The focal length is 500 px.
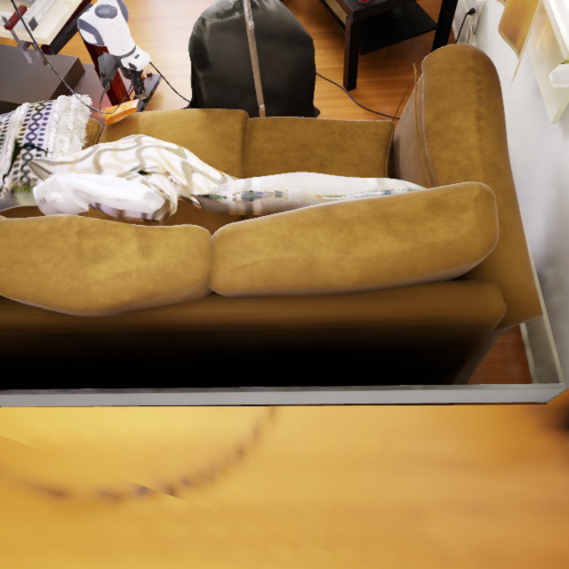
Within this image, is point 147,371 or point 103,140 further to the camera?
point 103,140

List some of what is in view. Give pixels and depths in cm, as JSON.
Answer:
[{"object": "white cloth", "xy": [64, 193], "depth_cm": 131.4}, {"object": "metal clothes rack", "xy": [251, 40], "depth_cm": 170.8}, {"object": "orange packet", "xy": [122, 111], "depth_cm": 181.5}]

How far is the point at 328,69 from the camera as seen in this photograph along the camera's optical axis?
8.569 ft

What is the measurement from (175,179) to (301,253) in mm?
574

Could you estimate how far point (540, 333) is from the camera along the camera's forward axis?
5.697 feet

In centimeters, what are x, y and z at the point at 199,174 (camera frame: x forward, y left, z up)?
(160.3, 27.2, 35.2)

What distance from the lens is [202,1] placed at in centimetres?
295.1

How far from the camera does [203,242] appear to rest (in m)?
1.161

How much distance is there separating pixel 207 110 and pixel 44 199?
765 mm

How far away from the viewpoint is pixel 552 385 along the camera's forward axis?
5.236 ft

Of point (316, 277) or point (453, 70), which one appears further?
point (453, 70)

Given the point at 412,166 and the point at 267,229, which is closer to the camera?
the point at 267,229

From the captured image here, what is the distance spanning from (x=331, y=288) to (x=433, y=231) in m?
0.258

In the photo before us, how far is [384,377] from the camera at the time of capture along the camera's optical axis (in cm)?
158.3

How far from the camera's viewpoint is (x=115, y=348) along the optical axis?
54.09 inches

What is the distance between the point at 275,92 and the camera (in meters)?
1.991

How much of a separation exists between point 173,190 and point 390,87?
1.537m

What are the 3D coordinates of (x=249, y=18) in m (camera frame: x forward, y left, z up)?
(1.636, 0.115, 0.872)
